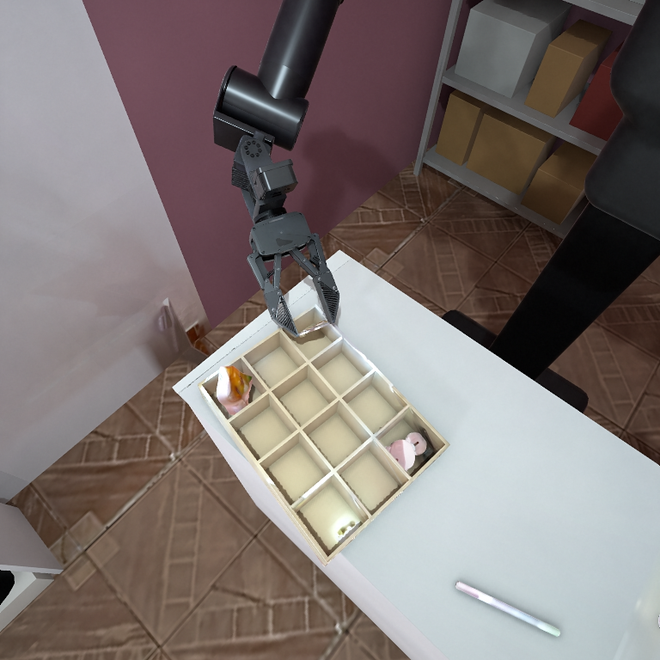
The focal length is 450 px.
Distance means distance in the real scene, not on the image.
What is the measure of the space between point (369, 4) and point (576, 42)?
2.652ft

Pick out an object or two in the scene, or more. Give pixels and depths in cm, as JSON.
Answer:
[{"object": "pastel pen", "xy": [502, 606], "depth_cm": 53.7}, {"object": "wooden divided tray", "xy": [310, 429], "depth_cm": 63.3}]

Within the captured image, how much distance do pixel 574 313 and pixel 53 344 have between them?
4.444ft

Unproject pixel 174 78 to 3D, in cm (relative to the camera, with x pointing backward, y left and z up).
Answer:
(-107.9, 37.5, 60.7)

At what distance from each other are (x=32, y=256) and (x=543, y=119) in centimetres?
186.5

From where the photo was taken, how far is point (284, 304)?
0.632 meters

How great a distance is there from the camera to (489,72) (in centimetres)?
185.4

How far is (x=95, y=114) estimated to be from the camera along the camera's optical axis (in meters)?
0.984

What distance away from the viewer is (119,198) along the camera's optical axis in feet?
3.796

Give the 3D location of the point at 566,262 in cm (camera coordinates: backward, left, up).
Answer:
(-90.9, -48.1, 13.7)

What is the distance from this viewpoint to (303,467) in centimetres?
62.4

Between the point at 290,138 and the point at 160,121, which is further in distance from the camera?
the point at 160,121

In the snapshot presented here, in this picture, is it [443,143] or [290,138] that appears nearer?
[290,138]

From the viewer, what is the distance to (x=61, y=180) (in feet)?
3.317

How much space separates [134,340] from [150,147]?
2.205ft

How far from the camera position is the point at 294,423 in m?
0.609

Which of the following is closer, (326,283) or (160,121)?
(326,283)

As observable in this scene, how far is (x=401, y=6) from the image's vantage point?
158.8cm
